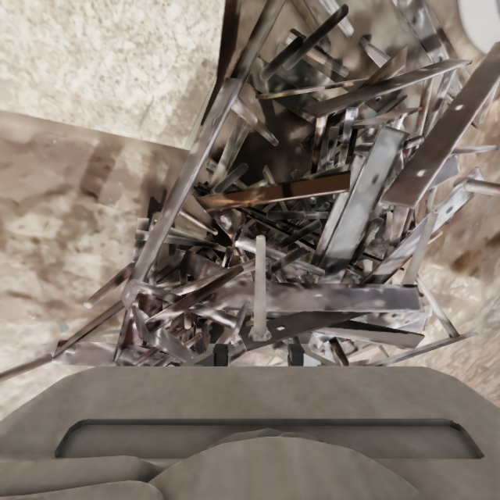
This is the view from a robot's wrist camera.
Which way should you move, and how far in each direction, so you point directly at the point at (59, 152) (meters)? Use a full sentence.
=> You point straight at the point at (59, 152) after moving 0.319 m to the left and 0.233 m up.
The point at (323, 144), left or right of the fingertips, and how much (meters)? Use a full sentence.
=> Laterally, the point at (323, 144) lies away from the gripper tips by 0.149 m to the right.
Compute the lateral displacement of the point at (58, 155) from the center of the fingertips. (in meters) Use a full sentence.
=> The left/right gap between the gripper fingers and the point at (58, 155) measures 0.323 m to the left.
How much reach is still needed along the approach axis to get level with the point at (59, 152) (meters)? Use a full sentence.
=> Measured along the approach axis, the fingertips are short of the point at (59, 152) by 0.198 m.
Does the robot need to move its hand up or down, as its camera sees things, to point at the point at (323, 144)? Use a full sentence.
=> In the wrist camera image, pointing straight at the point at (323, 144) requires the gripper to move up.
